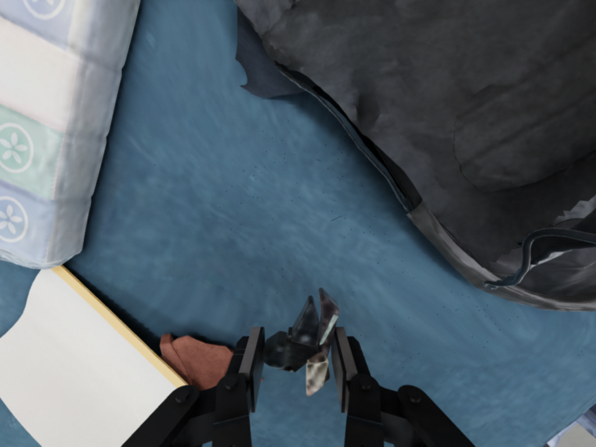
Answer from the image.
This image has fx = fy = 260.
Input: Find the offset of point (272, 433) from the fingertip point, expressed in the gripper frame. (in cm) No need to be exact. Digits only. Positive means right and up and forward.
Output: (-3, -18, +9)
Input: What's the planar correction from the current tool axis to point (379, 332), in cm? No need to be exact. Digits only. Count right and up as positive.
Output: (+8, -5)
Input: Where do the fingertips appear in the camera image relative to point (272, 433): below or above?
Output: above
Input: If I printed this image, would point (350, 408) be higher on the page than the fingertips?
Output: no
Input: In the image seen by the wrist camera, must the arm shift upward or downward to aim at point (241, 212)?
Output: up
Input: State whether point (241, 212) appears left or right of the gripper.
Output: left
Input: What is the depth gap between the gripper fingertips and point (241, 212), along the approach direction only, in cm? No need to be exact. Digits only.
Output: 9
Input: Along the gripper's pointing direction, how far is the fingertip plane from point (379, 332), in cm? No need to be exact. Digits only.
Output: 8
